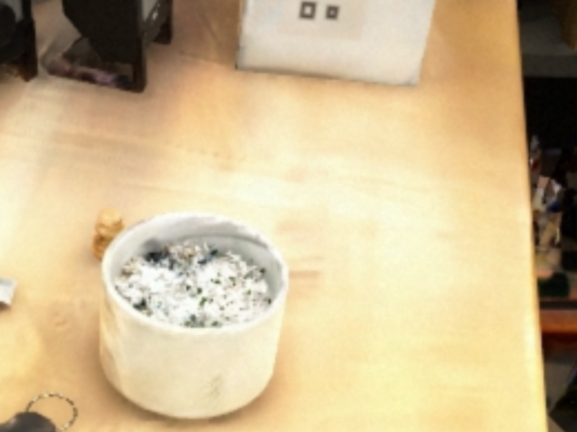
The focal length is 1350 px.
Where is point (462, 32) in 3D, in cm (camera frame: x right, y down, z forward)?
(11.1, -11.7, 88.0)

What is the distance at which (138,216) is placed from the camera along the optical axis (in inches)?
27.23

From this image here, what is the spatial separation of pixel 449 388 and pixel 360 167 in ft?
0.560

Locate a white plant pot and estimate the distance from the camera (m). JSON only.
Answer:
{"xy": [158, 306], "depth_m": 0.580}

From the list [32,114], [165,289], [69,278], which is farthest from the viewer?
[32,114]

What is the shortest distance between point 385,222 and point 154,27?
0.609 feet

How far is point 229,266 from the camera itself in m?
0.606

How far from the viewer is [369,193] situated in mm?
730

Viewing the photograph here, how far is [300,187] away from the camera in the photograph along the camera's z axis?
72.8 centimetres

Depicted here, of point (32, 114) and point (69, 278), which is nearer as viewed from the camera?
point (69, 278)

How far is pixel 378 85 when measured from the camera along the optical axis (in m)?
0.818

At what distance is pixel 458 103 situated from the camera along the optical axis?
2.664 feet

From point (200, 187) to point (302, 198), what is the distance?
54 mm

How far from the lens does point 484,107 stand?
812 mm

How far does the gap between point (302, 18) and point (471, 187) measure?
0.464 ft

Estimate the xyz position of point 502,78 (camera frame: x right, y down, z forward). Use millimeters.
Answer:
(130, -83, 840)

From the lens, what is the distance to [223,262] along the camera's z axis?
0.610 metres
